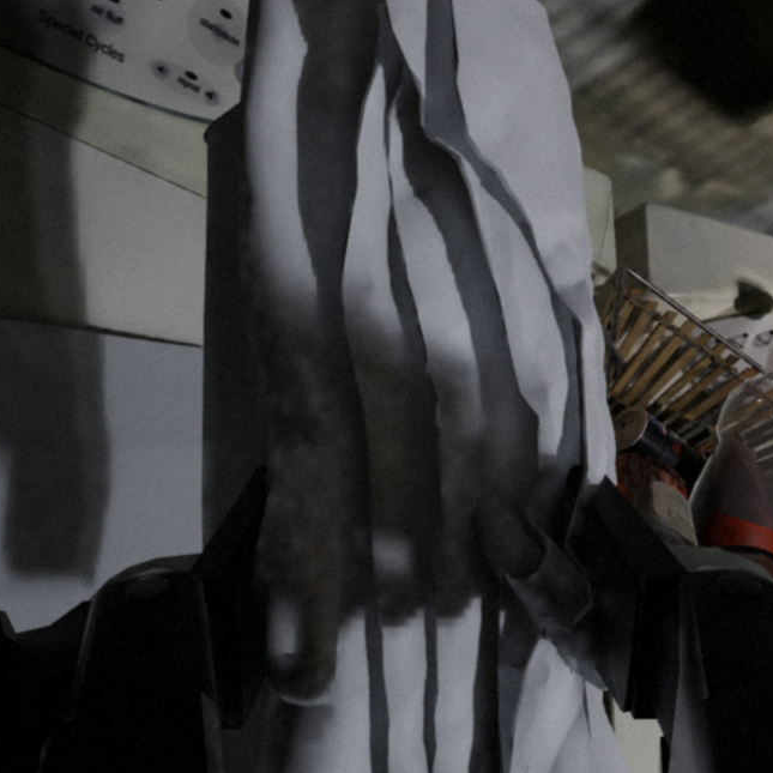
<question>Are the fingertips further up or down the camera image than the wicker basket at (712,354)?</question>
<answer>The fingertips are further down in the camera image.</answer>
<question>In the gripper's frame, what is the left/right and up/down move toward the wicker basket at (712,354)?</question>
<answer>It's 23.0 centimeters right and 4.8 centimeters down.</answer>
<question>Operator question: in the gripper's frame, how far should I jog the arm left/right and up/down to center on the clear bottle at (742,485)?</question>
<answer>Go 23.2 centimeters right and 13.0 centimeters down.</answer>
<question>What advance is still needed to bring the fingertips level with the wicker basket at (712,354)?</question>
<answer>I'd say 36.3 centimeters.</answer>
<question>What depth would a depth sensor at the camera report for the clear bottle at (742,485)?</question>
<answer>Maybe 44.2 centimeters.</answer>
